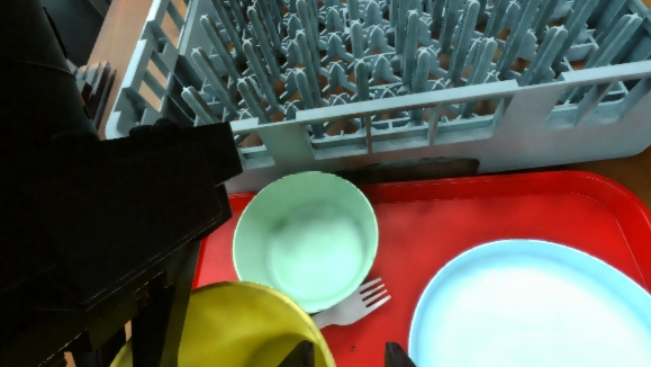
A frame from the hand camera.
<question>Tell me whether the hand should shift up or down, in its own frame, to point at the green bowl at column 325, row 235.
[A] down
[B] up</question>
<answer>A</answer>
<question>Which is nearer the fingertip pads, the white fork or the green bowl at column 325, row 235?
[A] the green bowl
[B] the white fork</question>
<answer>B</answer>
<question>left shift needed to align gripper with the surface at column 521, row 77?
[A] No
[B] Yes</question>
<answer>A</answer>
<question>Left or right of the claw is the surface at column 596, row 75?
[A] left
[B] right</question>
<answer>B</answer>
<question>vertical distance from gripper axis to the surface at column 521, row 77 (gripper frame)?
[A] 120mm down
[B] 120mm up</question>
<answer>B</answer>
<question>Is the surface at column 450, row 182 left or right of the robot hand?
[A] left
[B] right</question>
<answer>B</answer>
